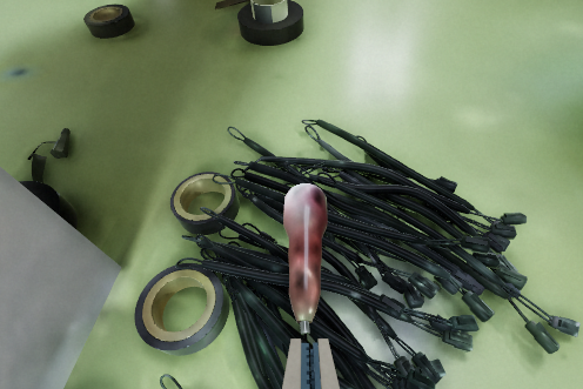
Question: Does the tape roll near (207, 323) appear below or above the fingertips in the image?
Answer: above

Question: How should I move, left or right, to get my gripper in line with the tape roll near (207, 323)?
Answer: left

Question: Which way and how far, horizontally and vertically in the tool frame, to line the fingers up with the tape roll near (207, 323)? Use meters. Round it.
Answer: left 0.06 m / down 0.02 m

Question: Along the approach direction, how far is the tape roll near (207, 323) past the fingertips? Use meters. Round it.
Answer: approximately 0.05 m

